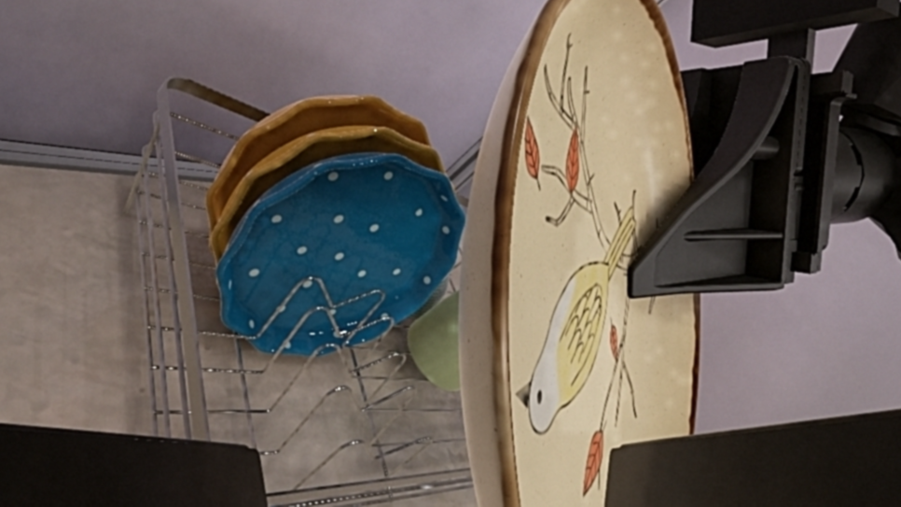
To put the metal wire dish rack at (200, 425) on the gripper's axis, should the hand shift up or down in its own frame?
Down.
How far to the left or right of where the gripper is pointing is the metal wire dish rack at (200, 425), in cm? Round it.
Left 12 centimeters.
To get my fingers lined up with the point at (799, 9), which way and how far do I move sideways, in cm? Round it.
Right 16 centimeters.
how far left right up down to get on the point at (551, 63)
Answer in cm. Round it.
Right 3 centimeters / up 5 centimeters.
